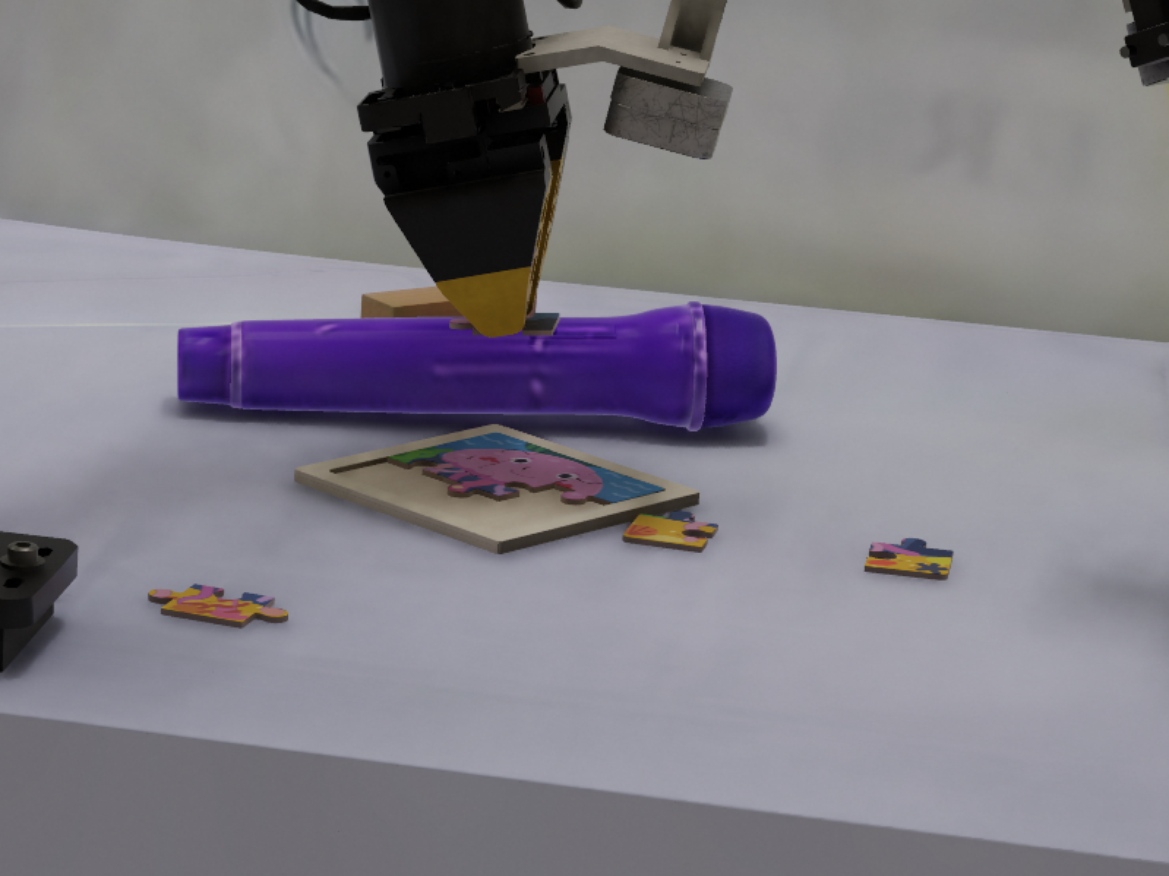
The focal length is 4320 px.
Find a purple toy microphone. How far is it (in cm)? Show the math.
Location: (705, 380)
Edge pixels: (177, 366), (776, 366)
Span in pixels = 776 - 177 = 599 px
Actual span ≈ 23.5 cm
Distance from the camera = focal length · actual span / span in pixels = 4320 · 23.5 / 599 = 169.5 cm
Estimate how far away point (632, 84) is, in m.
1.569
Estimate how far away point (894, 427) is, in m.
1.741
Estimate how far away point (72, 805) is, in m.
1.364
